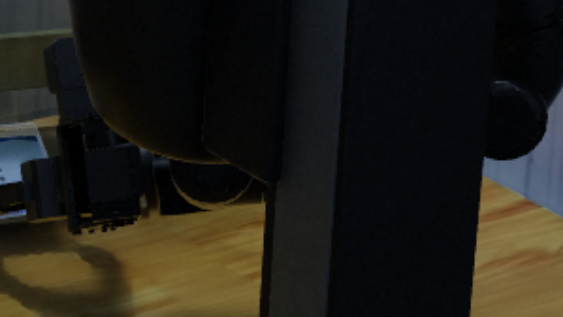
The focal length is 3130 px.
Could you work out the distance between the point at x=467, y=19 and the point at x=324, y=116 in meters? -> 0.13 m.
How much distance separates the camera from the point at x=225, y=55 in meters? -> 2.41 m.
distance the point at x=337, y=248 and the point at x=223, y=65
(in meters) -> 0.17 m.
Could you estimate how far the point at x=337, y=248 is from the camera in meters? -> 2.37 m.
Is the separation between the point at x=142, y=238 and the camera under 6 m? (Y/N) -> Y.
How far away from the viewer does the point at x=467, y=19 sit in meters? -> 2.37 m.
